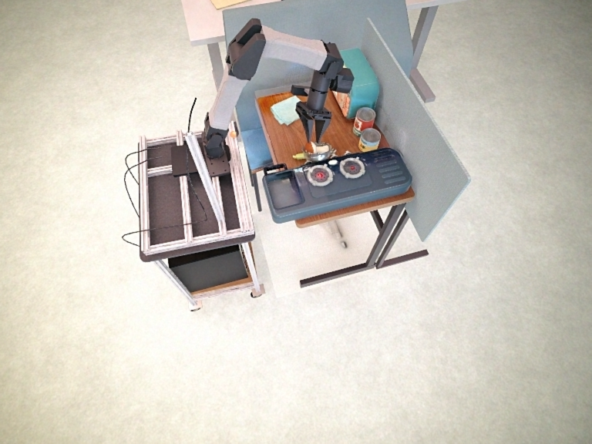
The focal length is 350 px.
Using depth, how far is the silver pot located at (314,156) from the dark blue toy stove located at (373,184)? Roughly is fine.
21 centimetres.

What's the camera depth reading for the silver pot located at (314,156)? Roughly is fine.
114 centimetres.

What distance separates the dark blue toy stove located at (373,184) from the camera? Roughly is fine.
112 centimetres.

